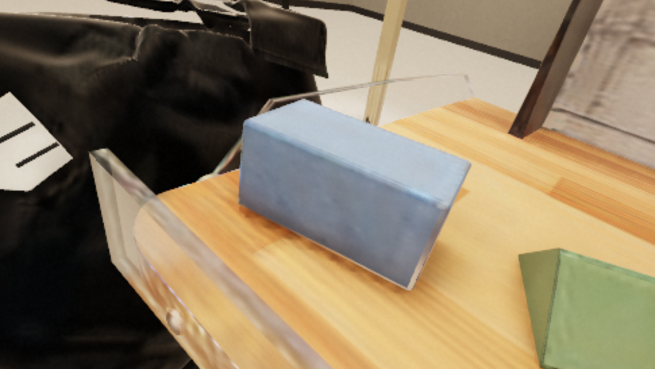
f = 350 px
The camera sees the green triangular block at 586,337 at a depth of 3.0 in.
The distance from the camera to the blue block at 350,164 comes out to 3.3 in.
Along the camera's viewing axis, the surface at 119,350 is 12.3 in out.
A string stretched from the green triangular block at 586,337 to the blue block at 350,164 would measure 2.7 in.
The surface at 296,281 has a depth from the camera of 3.6 in.
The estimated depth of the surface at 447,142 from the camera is 7.2 in.
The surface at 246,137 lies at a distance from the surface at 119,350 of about 11.8 in.
